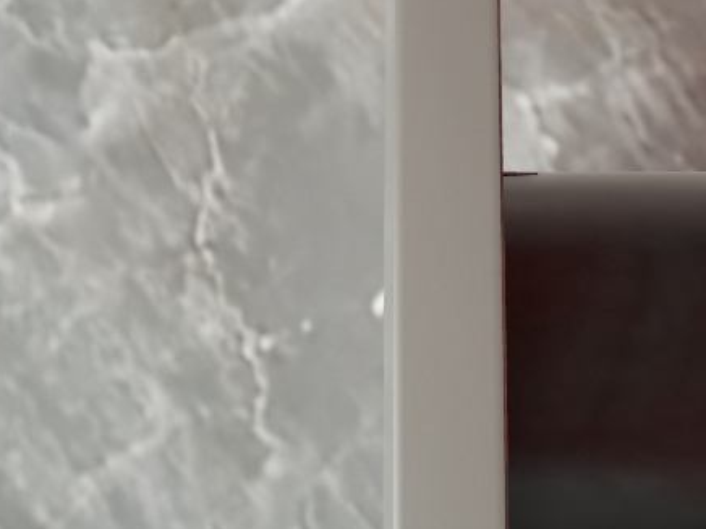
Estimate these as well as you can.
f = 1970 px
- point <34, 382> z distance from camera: 0.269 metres
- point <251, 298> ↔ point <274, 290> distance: 0.003 metres
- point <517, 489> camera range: 0.114 metres
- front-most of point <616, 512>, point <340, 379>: point <616, 512>
